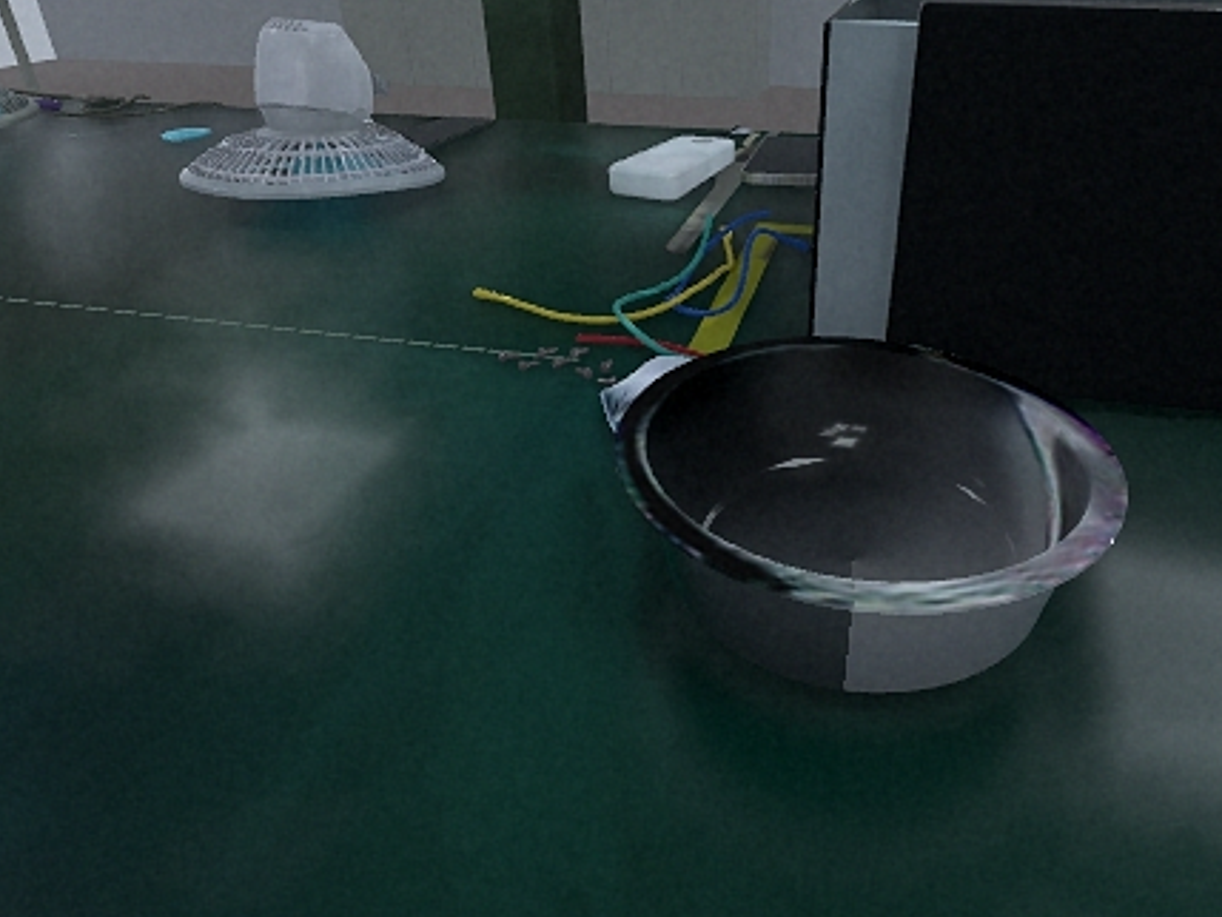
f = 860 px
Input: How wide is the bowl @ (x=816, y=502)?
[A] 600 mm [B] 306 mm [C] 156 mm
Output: C
